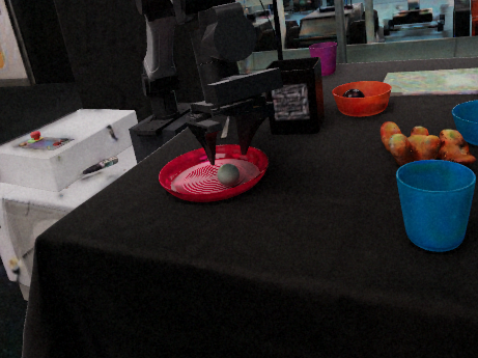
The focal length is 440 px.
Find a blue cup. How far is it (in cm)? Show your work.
Position in the image: (446, 218)
Opposite edges: (436, 160), (436, 251)
Apparent span = 251 - 160 = 91 px
Physical span ≈ 10.2 cm
Distance = focal length × physical span / apparent span = 440 × 10.2 / 91 = 49.3 cm
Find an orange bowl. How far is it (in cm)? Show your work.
Position in the image: (353, 105)
Opposite edges: (335, 98), (388, 98)
Apparent span = 388 - 335 = 53 px
Physical span ≈ 10.3 cm
Distance = focal length × physical span / apparent span = 440 × 10.3 / 53 = 85.5 cm
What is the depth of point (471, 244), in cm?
49.2
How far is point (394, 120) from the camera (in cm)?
85.9
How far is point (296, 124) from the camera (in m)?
0.867
